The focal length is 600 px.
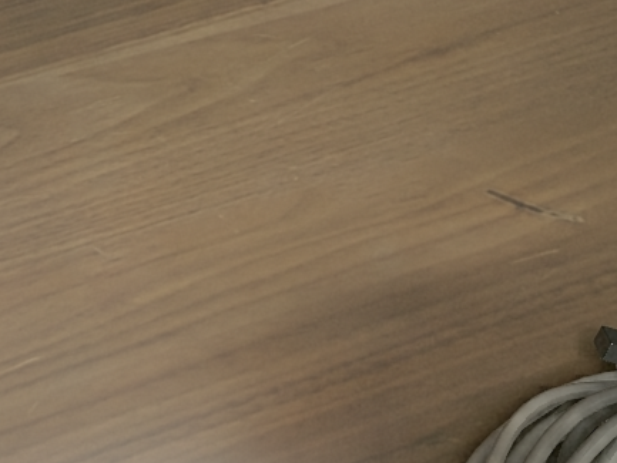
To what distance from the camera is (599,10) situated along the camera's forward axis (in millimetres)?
284

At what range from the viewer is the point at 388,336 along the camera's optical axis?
0.729ft

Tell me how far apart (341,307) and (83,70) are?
5.77 inches

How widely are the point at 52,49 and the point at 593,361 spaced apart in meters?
0.25

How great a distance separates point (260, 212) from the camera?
236mm

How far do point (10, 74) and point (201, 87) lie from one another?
81mm

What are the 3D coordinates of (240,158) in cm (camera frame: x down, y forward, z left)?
(-2.9, 24.3, 2.8)

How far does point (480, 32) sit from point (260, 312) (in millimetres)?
158

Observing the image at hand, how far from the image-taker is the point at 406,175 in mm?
247

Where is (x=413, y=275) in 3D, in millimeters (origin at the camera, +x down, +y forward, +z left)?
(17, 232, -40)

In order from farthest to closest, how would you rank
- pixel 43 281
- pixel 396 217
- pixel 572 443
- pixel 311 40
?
1. pixel 311 40
2. pixel 396 217
3. pixel 43 281
4. pixel 572 443

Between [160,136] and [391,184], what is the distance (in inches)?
3.74

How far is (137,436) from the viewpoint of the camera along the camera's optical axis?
0.20 meters

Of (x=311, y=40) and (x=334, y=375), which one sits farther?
(x=311, y=40)

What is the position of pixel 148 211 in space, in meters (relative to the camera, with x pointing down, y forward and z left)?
(-0.008, 0.232, 0.062)

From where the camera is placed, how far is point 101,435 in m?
0.20

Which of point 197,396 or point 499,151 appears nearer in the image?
point 197,396

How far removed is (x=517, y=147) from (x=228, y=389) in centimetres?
15.1

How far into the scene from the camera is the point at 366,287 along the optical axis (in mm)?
228

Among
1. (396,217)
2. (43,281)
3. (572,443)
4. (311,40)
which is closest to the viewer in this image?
(572,443)

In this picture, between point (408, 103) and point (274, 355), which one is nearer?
point (274, 355)

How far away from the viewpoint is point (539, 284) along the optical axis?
9.24 inches

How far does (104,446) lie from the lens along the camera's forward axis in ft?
0.66
